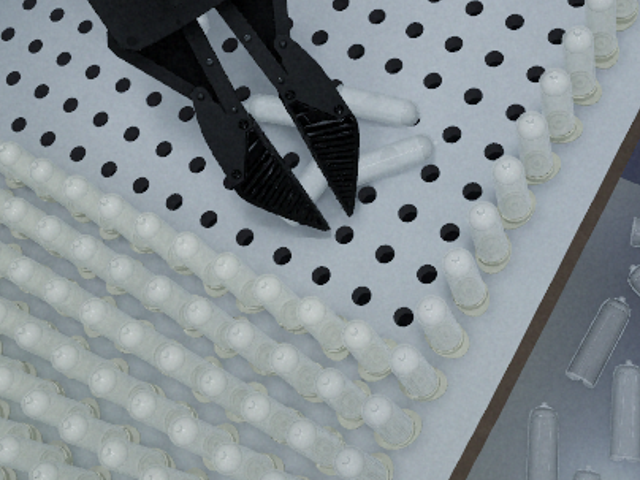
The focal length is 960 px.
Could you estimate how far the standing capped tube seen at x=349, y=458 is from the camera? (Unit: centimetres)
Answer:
Roughly 40.3 centimeters.
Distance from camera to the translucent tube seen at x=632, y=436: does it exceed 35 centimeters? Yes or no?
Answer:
yes
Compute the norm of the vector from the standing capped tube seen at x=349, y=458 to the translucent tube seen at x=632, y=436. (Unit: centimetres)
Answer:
Roughly 14.8 centimeters in a straight line.
